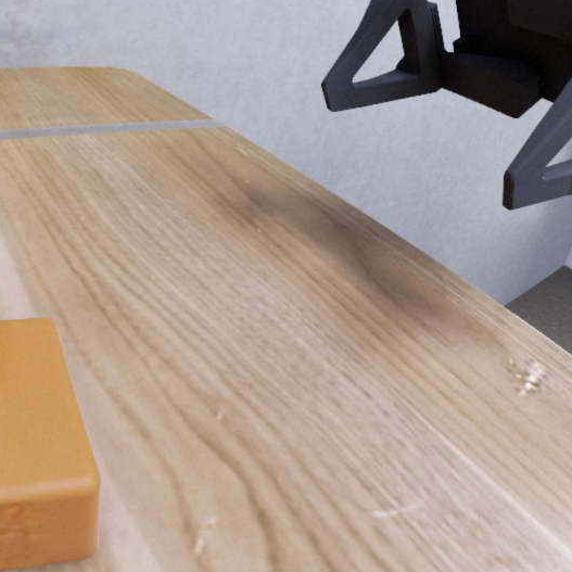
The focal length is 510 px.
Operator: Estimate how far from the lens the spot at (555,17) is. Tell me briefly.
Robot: 16.2cm, roughly.
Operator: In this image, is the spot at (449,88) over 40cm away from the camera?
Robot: no
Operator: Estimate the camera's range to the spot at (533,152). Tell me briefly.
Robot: That's 14.0cm.
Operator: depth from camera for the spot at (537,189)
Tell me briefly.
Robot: That's 15.1cm.
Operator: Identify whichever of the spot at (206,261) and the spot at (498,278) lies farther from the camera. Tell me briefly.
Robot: My answer is the spot at (498,278).
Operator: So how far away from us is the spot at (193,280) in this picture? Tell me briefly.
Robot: It's about 22.1cm away.
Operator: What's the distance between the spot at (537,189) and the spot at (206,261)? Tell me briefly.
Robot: About 14.7cm.
